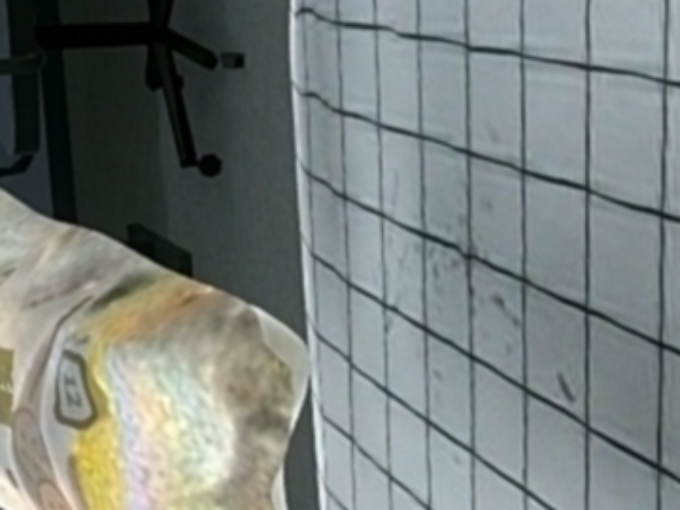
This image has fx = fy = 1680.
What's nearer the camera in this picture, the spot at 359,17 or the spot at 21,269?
The spot at 21,269
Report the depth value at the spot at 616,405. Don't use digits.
Fifty-two centimetres
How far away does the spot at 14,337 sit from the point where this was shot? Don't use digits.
Forty-nine centimetres
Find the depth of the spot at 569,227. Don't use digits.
Fifty-four centimetres
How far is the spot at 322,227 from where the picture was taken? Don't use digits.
Eighty centimetres
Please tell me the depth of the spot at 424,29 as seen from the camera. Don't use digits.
Sixty-five centimetres
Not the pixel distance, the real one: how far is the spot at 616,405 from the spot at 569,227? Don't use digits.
Six centimetres
